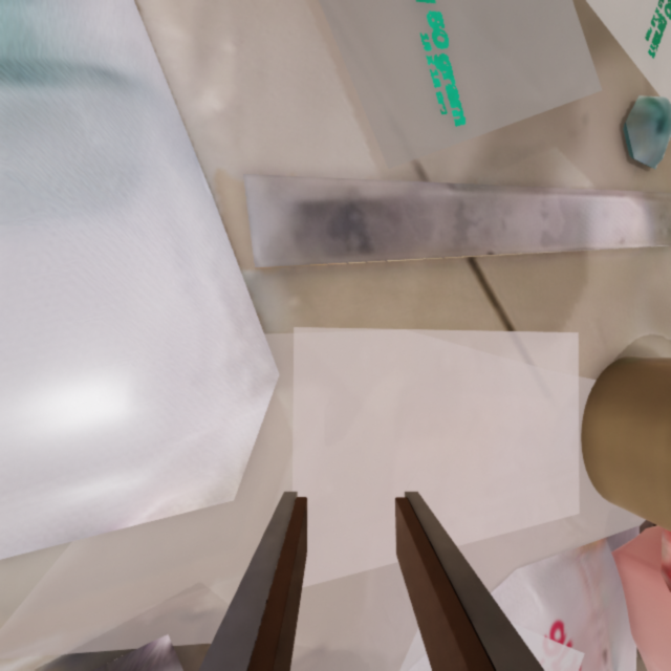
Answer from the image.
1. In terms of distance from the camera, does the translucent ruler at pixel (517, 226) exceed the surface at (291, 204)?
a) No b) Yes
b
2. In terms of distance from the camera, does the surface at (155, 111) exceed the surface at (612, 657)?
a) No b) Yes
a
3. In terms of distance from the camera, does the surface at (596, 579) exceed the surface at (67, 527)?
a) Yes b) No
a
